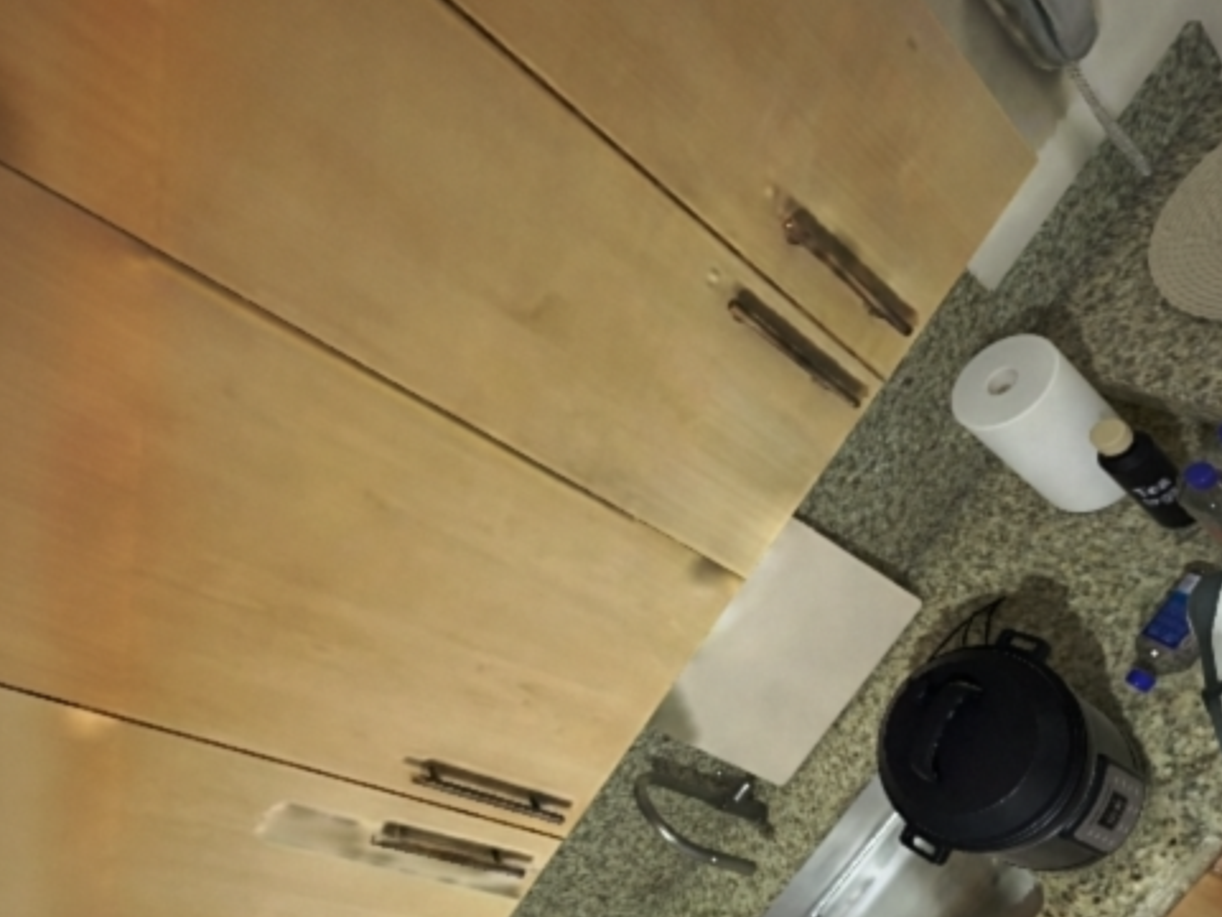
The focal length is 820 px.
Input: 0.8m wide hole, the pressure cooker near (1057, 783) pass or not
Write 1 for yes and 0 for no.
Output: 1
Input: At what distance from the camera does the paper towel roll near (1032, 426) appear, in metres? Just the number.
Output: 1.131
